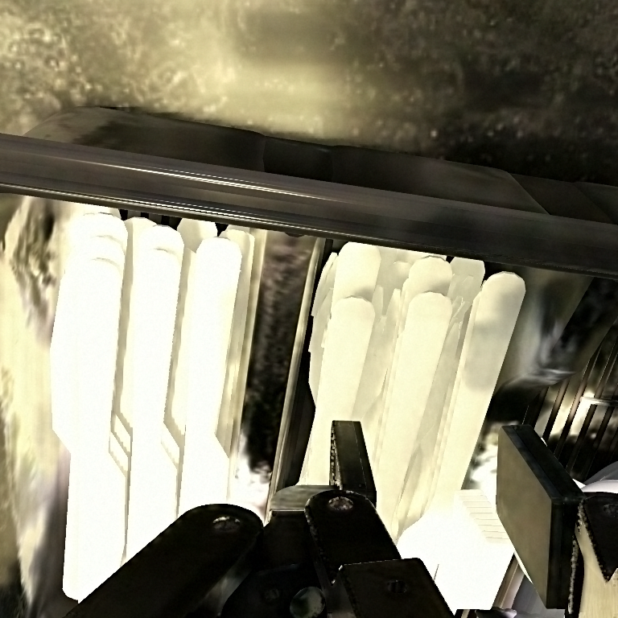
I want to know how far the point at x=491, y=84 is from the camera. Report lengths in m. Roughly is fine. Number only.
0.23
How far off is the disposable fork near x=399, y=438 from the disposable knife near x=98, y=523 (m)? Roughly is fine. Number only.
0.11
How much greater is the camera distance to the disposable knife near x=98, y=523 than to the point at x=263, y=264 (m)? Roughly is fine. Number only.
0.05
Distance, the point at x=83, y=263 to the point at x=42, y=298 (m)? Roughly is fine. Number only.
0.04
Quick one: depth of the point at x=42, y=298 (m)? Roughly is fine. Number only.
0.23
